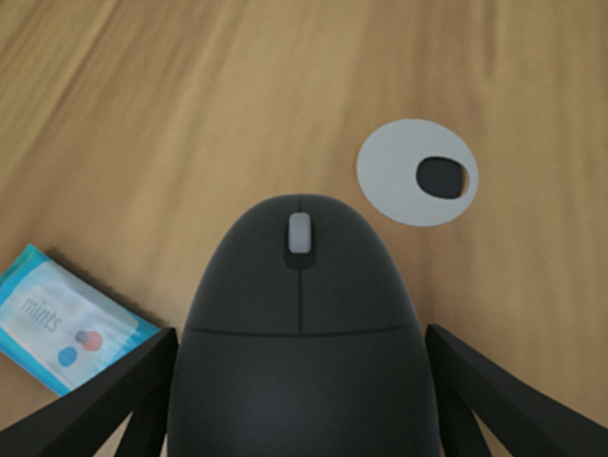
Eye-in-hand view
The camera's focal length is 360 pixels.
The grey cable hole cover @ (376, 166) appears at a camera distance of 0.205 metres.
The depth of pixel (198, 436) is 0.075 metres.
The z-distance from the camera to pixel (444, 416) is 0.091 metres.
Looking through the camera, pixel (2, 326) is about 0.161 metres away.
The distance of pixel (444, 416) from the grey cable hole cover @ (376, 166) is about 0.141 metres.
Seen from the camera, pixel (472, 418) lies at a depth of 0.088 metres.
